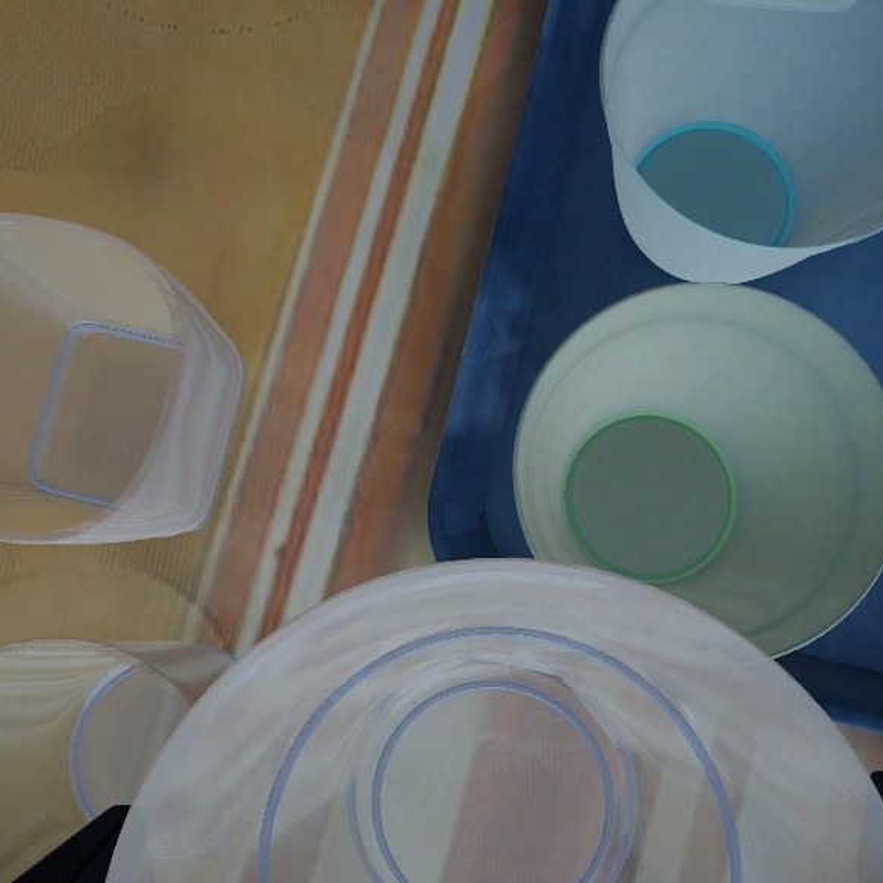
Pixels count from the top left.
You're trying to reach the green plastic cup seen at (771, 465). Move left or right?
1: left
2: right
2
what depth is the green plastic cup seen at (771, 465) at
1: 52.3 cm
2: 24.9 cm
2
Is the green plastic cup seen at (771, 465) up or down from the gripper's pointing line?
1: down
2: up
1
